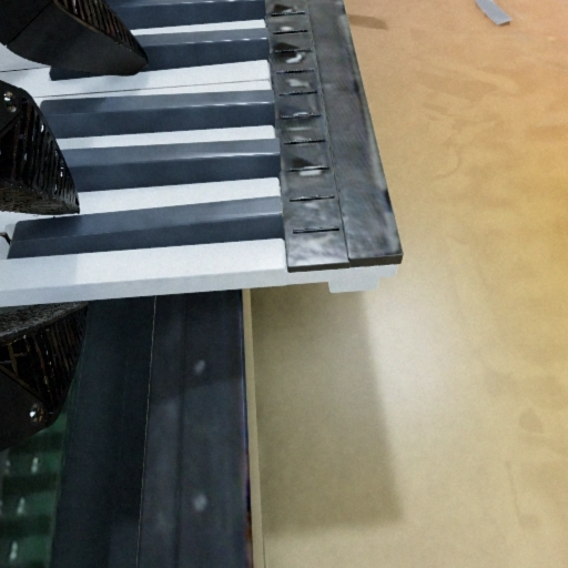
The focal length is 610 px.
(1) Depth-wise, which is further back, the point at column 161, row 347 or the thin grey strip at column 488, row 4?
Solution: the thin grey strip at column 488, row 4
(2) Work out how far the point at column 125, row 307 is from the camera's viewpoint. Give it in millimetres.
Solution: about 277 millimetres
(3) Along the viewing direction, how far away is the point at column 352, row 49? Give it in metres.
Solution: about 0.245 metres
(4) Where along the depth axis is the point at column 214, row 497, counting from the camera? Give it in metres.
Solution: about 0.180 metres
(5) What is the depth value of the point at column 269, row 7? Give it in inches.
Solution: about 10.5 inches
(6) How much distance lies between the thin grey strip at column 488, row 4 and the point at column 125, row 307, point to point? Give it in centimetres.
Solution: about 31.4 centimetres
